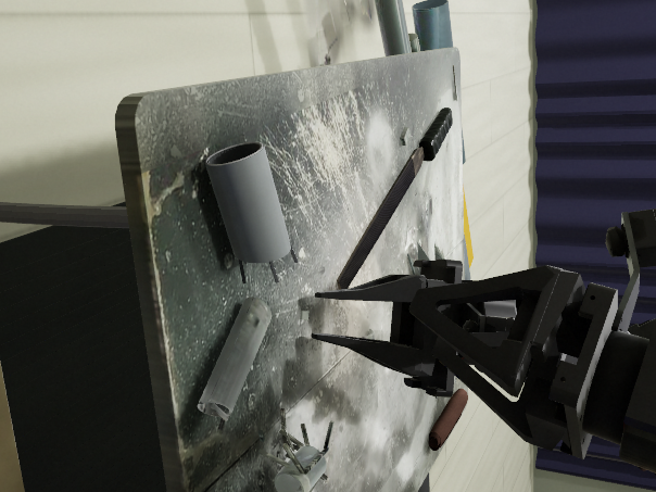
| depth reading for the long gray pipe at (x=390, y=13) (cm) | 108.4 |
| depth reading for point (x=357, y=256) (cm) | 65.9 |
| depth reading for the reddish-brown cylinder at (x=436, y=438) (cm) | 87.1 |
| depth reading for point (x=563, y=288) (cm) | 38.1 |
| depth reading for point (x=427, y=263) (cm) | 60.6 |
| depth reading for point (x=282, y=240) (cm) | 46.5 |
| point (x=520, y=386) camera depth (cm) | 37.9 |
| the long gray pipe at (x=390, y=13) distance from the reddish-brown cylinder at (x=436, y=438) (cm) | 59.6 |
